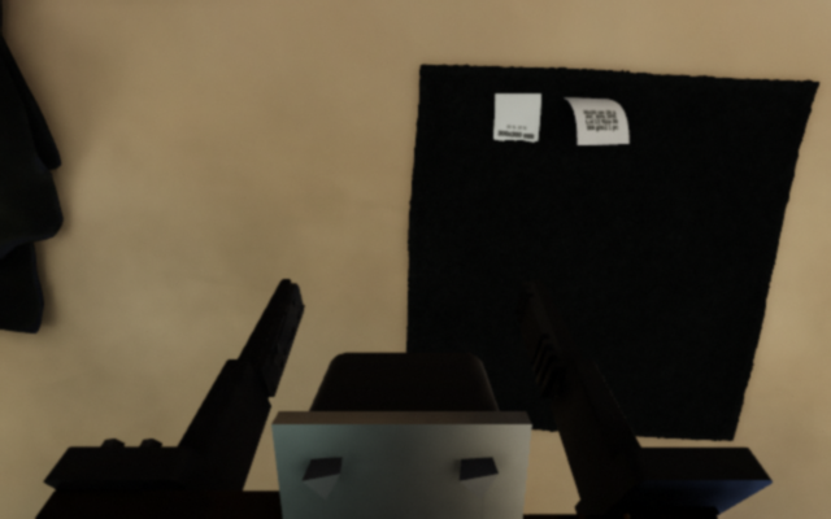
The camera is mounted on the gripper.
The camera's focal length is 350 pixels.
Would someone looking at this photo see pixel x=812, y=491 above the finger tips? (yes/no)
No.
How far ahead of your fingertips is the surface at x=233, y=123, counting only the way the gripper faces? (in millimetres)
194 mm ahead.
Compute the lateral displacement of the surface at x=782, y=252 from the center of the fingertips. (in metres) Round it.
Best guess: 0.31 m to the right.
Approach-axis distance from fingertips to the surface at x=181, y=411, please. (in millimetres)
I'd say 70 mm.
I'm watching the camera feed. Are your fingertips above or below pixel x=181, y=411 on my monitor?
The fingertips appear above pixel x=181, y=411 in the camera image.
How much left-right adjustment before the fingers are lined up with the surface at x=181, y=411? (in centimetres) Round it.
22 cm to the left to line up with the surface at x=181, y=411.
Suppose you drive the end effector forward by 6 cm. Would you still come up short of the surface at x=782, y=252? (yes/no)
yes
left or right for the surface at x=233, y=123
Left, that's it.
